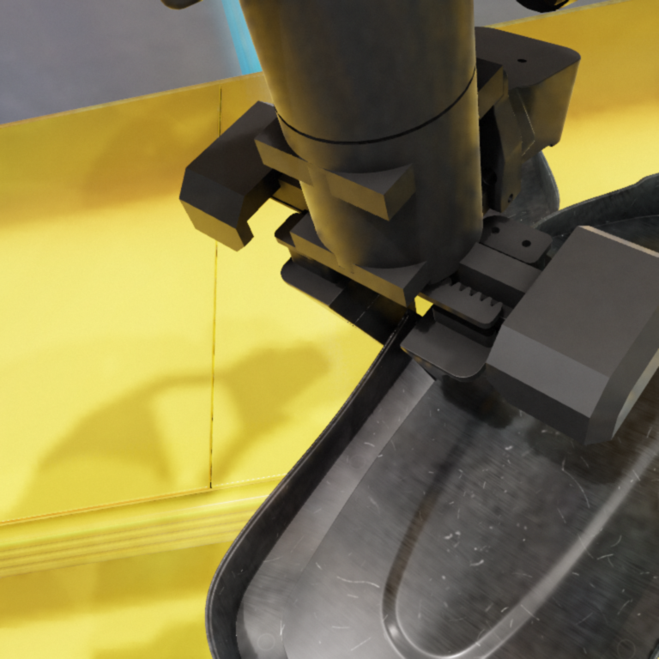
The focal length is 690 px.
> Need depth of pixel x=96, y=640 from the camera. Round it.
About 0.92 m
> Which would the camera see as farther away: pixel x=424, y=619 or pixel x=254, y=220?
Pixel x=254, y=220
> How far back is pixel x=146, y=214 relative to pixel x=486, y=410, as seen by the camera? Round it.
About 0.30 m
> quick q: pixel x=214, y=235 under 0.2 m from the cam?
No
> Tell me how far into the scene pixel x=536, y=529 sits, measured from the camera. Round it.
About 0.28 m
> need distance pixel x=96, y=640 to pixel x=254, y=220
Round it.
About 0.66 m
